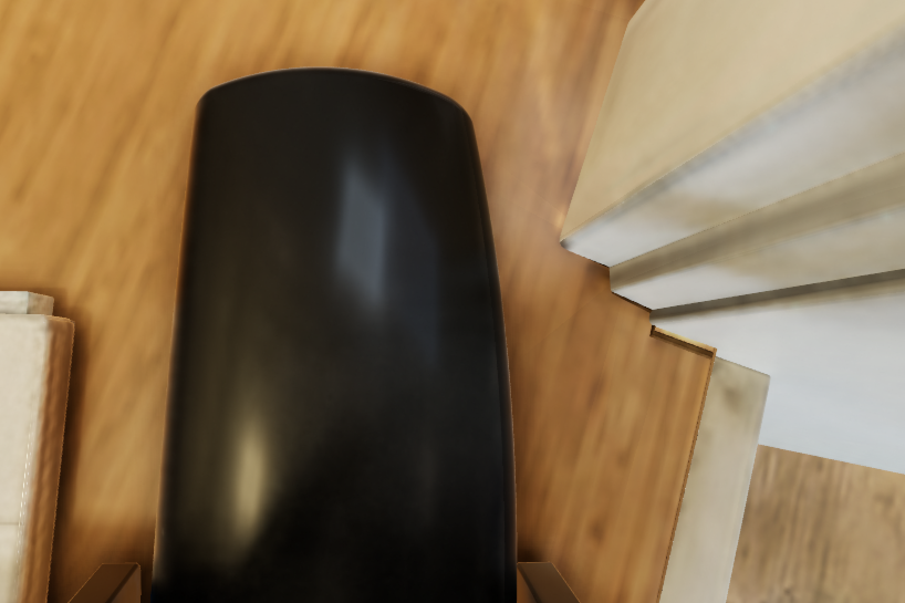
The spot at pixel x=902, y=468, relative to the gripper: left side or right side? Reply in plain English.
Answer: From what I can see, right.
The spot at pixel x=72, y=22, relative to the gripper: left side or right side? Reply in plain English.
Answer: From what I can see, left.
how far in front of the tool tip is the spot at pixel x=902, y=468, along the approach
Reply in plain English.
Answer: Roughly 8.2 centimetres.
How far must I push the gripper forward so the fingertips line up with the spot at pixel x=72, y=22? Reply in plain English.
Answer: Around 0.9 centimetres to go.
vertical offset of the spot at pixel x=72, y=22 from the tool axis in the end effector's frame? Reply in plain English.
Answer: Just 12.5 centimetres up.
